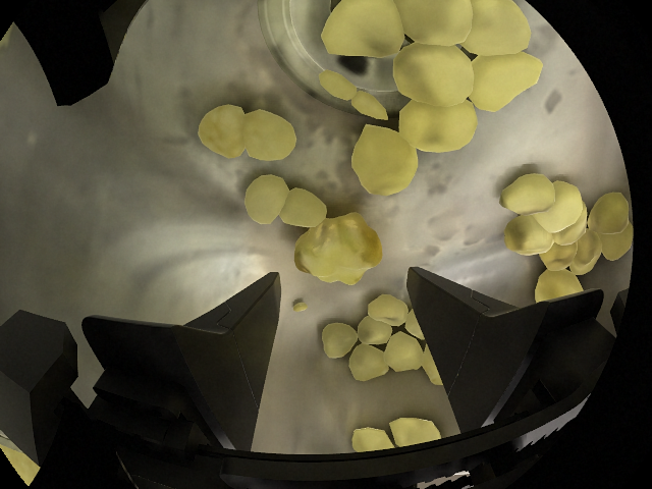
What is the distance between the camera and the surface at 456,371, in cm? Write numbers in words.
Seven centimetres.
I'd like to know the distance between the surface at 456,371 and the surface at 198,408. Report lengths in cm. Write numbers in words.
Eight centimetres.
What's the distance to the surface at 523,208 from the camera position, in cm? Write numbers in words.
Ten centimetres.
